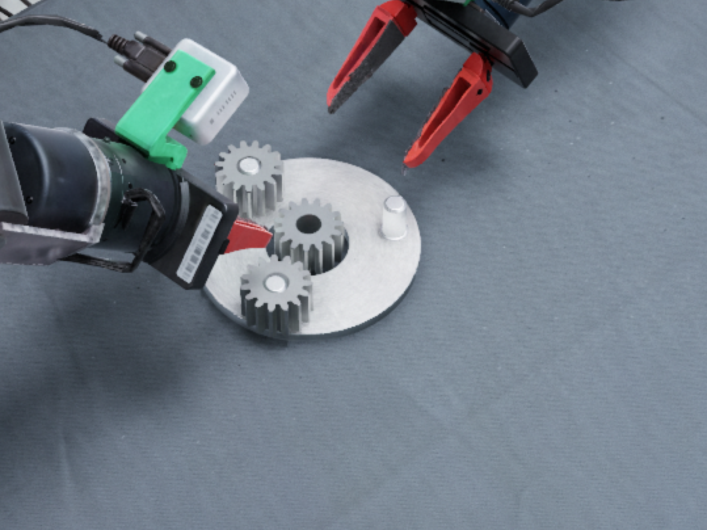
If I drew a straight line from the gear at pixel x=282, y=314 to pixel x=70, y=66, how long would it be in meters?
0.271 meters
Based on this photo, what's the distance between pixel x=694, y=448 and pixel x=360, y=344 in meters?
0.201 meters
The gear at pixel x=282, y=314 — depth in meters?
1.120 meters
